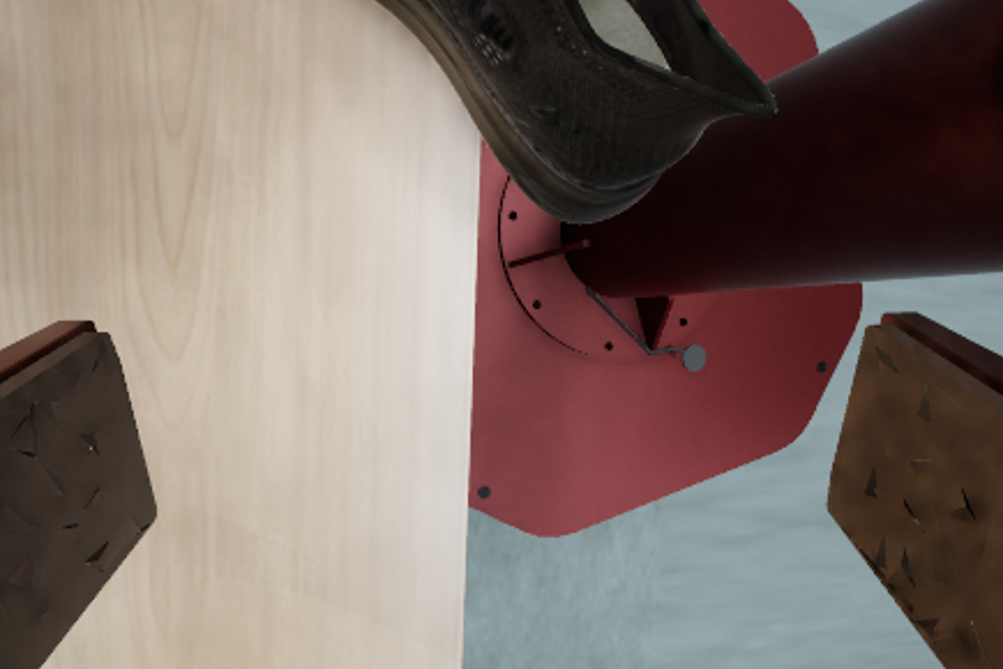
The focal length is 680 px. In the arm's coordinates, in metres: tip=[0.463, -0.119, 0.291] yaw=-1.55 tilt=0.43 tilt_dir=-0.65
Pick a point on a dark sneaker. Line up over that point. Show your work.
Dark sneaker: pixel (554, 84)
Spot straight below the gripper: (354, 345)
Gap right in the picture ~ 0.066 m
Gap up in the picture ~ 0.092 m
Picture right, in the arm's axes = (cos(yaw), sin(yaw)) = (cos(-1.55), sin(-1.55)) = (0.021, -1.000)
Picture up, in the arm's axes = (-sin(yaw), cos(yaw)) = (1.000, 0.021)
Move = gap right * picture right + gap up * picture up = 0.066 * (0.021, -1.000) + 0.092 * (1.000, 0.021) = (0.093, -0.064) m
New position = tip + move = (0.463, -0.119) + (0.093, -0.064) = (0.556, -0.183) m
Length of the move = sqrt(0.093**2 + (-0.064)**2) = 0.113 m
Lined up to begin with (within 0.02 m)? 0.113 >= 0.02, so no
